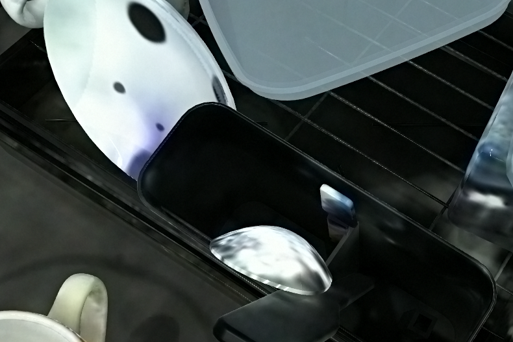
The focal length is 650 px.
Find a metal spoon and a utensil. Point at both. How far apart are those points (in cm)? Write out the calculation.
Metal spoon: pixel (299, 269), depth: about 20.1 cm
Utensil: pixel (341, 209), depth: about 26.7 cm
Gap in the image plane: about 2.6 cm
Depth gap = 26.7 - 20.1 = 6.6 cm
Straight-line distance = sqrt(gap in the image plane^2 + depth gap^2) = sqrt(2.6^2 + 6.6^2) = 7.1 cm
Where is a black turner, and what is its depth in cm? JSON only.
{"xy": [278, 339], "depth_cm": 16.7}
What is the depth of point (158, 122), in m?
0.397
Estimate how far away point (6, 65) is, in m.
0.432
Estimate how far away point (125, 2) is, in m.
0.343
